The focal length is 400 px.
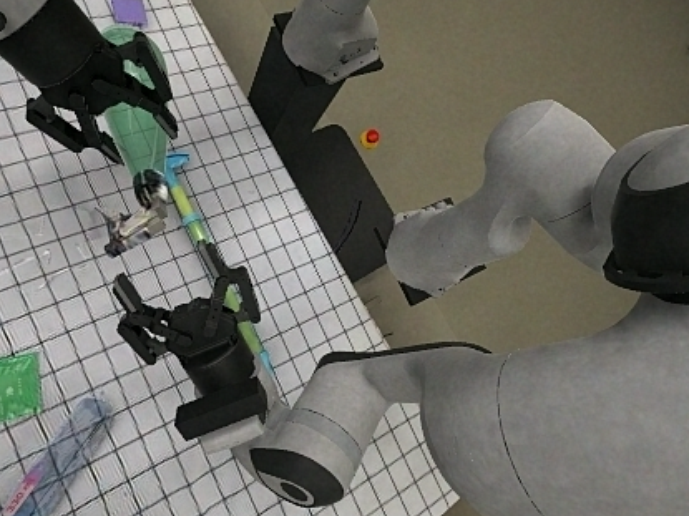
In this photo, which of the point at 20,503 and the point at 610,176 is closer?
the point at 610,176

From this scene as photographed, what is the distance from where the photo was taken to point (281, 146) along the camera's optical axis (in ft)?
3.700

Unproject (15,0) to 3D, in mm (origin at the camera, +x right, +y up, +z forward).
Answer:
(-226, 178, 244)

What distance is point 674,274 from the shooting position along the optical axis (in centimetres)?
22.2

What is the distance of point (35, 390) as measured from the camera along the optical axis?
509 millimetres

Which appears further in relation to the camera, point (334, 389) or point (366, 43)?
point (366, 43)

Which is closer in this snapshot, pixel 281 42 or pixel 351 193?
pixel 281 42

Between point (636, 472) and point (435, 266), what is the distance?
0.545m

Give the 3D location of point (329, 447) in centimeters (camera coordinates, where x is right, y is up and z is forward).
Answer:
(-1.9, -19.5, 41.0)

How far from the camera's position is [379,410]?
476mm

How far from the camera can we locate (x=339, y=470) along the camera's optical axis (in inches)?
15.98

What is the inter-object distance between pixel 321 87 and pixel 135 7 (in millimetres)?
404

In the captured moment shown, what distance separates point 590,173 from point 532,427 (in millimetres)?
368

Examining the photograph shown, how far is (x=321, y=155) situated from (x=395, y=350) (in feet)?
3.806

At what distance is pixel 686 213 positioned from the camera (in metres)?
0.218

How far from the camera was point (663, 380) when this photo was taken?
210 millimetres

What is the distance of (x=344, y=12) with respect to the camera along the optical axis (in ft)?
2.406
